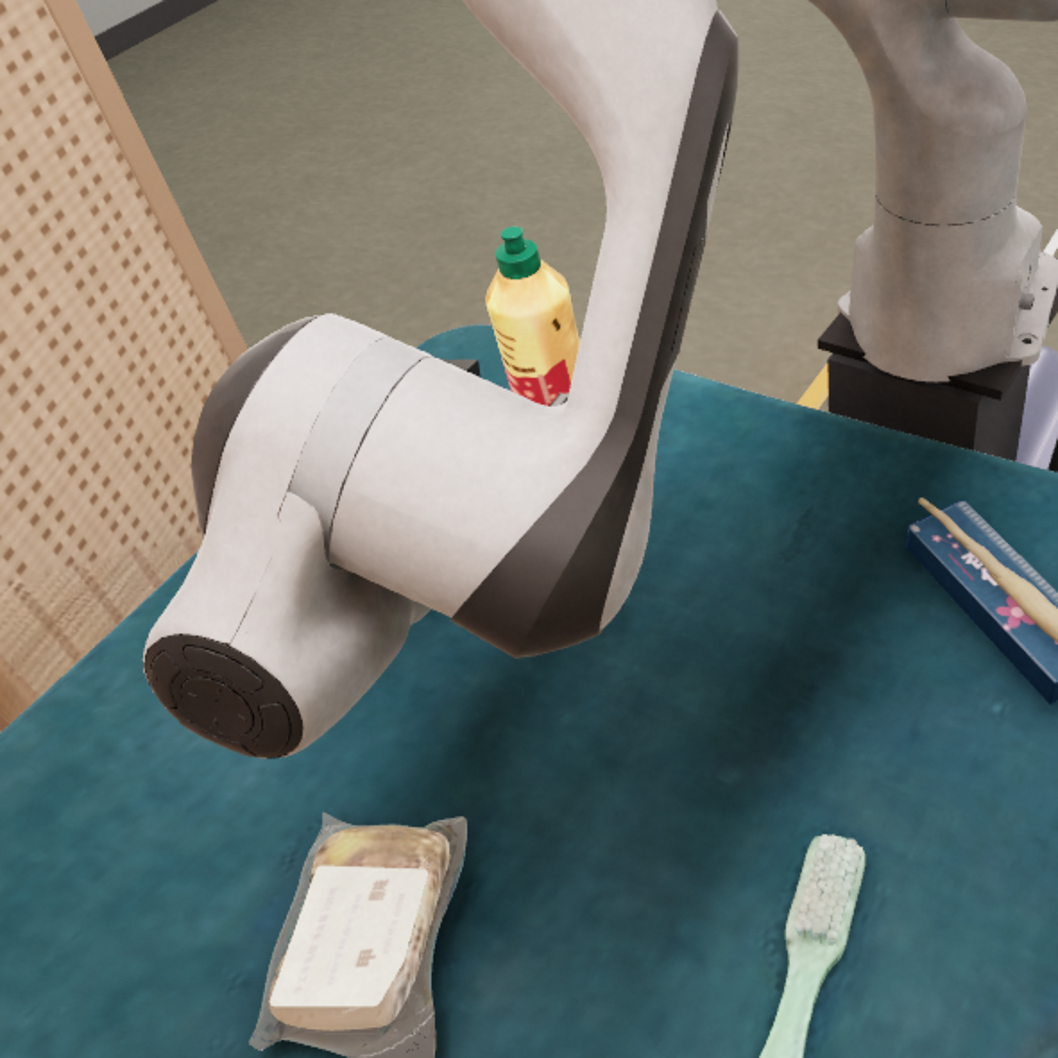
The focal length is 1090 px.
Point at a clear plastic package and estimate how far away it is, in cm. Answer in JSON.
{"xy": [339, 924], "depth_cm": 60.8}
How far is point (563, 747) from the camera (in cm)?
71.5
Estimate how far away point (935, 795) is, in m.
0.661
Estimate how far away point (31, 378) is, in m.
0.924
